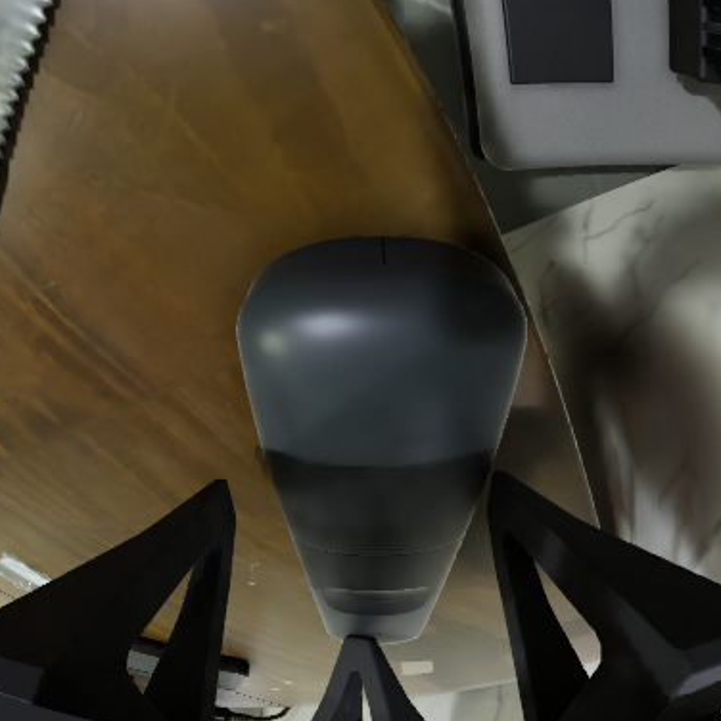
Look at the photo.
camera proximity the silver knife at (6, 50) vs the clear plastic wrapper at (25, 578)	The silver knife
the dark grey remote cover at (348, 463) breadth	5 cm
